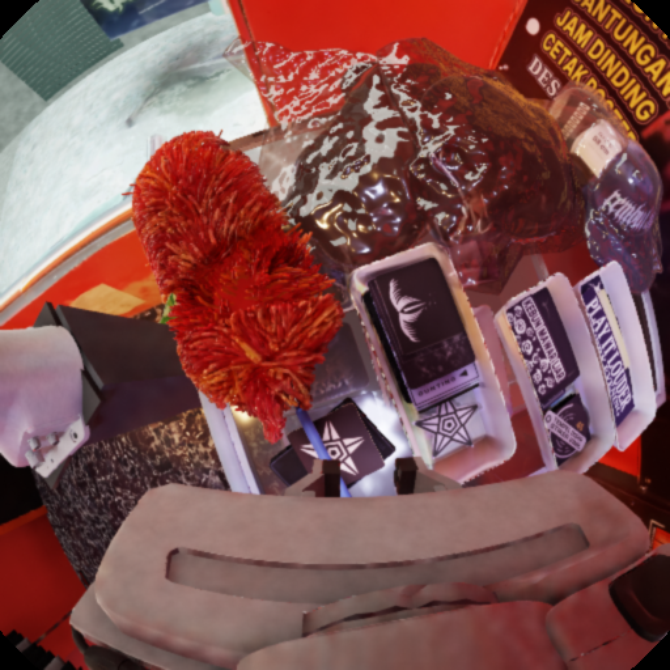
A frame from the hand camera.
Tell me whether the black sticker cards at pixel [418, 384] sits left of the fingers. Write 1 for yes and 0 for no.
0

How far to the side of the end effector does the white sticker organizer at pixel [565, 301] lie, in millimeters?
Right 204 mm.

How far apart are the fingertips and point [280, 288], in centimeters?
About 13.9 cm.

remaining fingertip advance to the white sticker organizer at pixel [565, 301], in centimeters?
About 8.7 cm.

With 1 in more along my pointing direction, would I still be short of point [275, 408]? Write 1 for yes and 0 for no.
1

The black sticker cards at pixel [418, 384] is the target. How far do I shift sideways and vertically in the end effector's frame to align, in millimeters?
Right 49 mm / up 25 mm.

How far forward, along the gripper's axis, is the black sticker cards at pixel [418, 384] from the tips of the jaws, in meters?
About 0.083 m.

